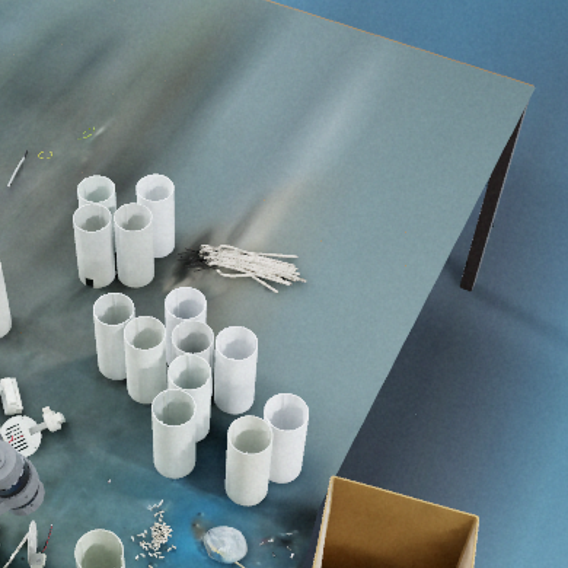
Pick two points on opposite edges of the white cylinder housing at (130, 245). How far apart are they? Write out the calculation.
Actual span ≈ 8.0 cm
Edge pixels: (116, 246), (152, 244)
Apparent span = √((152 − 116)² + (246 − 244)²) = 36 px
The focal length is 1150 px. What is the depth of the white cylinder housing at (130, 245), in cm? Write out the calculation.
Distance = focal length × actual span / apparent span = 1150 × 8.0 / 36 = 255.6 cm
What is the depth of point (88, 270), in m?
2.587
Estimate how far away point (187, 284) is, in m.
2.632
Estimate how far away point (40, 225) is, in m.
2.763
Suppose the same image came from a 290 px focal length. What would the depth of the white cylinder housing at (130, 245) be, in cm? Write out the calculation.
Distance = focal length × actual span / apparent span = 290 × 8.0 / 36 = 64.4 cm
